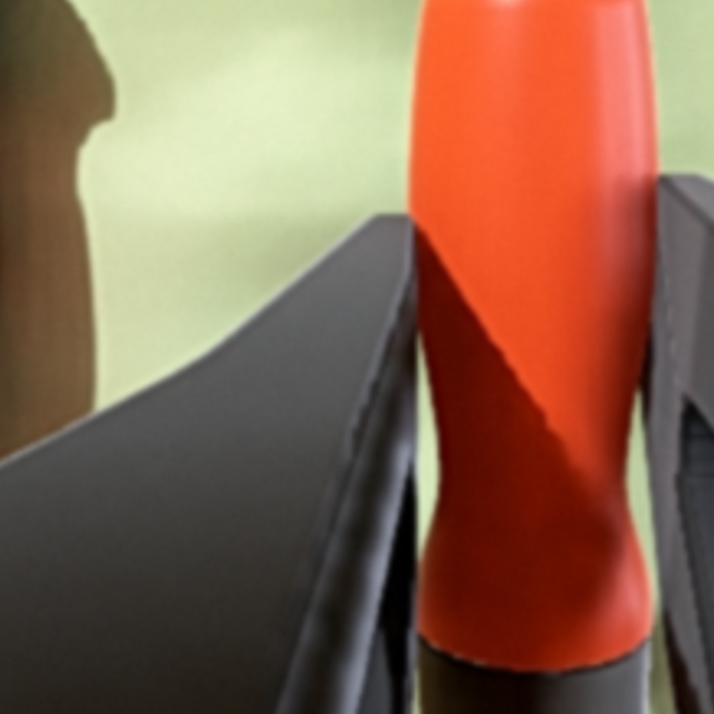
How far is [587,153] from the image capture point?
0.265 ft

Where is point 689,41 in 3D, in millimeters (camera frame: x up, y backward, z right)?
(27, -125, 28)

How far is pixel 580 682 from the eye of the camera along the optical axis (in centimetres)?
8.8

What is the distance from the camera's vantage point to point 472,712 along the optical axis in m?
0.089

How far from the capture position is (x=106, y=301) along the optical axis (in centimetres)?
13.1

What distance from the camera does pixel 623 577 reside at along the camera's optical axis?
0.290ft

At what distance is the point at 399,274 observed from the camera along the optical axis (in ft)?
0.234

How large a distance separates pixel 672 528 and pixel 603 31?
27 mm

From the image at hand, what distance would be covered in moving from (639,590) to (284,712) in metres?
0.060

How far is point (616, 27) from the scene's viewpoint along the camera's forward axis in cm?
8.1

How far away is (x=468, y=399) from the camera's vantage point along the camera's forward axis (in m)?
0.086

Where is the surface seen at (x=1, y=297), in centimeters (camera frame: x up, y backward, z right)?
(0.5, -13.2, -3.1)
